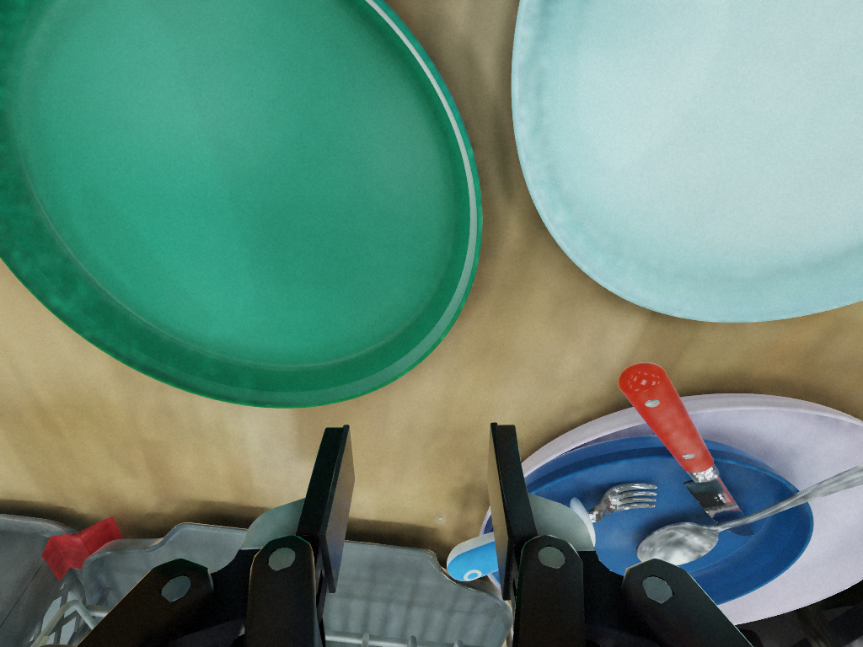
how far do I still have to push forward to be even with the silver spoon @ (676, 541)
Something like 97 millimetres.
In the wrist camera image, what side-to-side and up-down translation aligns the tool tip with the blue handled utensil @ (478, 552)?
Just 28 millimetres right and 133 millimetres down.
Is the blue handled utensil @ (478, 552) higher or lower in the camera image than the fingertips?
In the camera image, the blue handled utensil @ (478, 552) appears lower than the fingertips.
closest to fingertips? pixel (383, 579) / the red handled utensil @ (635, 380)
Should be the red handled utensil @ (635, 380).
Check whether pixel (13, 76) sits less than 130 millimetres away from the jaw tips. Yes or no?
No
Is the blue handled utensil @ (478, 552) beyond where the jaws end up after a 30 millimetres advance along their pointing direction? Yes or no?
Yes
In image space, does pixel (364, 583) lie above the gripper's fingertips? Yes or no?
No.
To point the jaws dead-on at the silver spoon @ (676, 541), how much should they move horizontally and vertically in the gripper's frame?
It's 160 millimetres right and 165 millimetres down in the gripper's frame.
